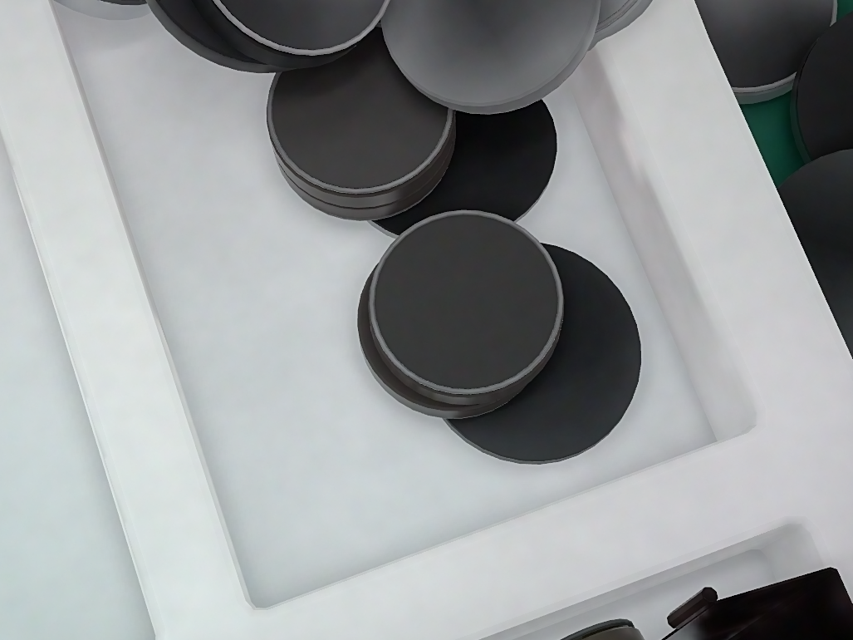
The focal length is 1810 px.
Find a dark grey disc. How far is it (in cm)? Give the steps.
Pixel: (469, 297)
Edge pixels: (367, 307), (563, 307)
Size in the image = 563 - 367 = 196 px
Actual size ≈ 3.4 cm
Depth = focal length * actual size / size in the image = 1810 * 3.4 / 196 = 31.4 cm
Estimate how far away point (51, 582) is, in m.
0.33
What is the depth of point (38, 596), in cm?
32.6
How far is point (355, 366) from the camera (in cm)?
33.3
